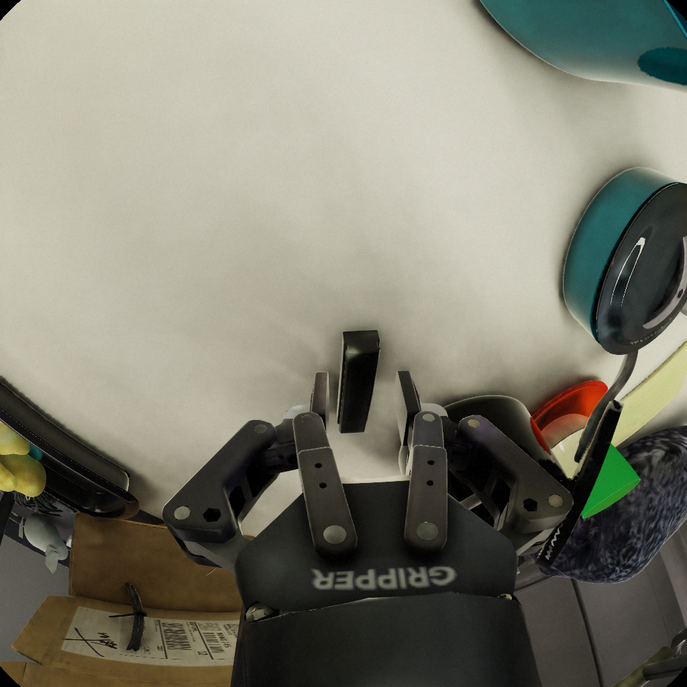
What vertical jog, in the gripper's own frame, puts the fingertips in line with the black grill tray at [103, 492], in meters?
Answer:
down 0.181m
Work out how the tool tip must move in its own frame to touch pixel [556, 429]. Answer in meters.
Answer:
right 0.166m, down 0.062m and forward 0.023m
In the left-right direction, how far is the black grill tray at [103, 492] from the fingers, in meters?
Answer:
left 0.292m
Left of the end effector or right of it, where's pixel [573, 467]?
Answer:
right
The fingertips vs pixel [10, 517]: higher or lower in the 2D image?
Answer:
higher
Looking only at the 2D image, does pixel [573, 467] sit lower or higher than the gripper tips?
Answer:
lower
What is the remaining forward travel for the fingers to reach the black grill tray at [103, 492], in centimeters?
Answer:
about 3.2cm
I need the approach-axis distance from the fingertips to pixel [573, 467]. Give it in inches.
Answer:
about 0.9in
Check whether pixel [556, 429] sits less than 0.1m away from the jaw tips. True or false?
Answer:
false
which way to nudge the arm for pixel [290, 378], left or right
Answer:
left
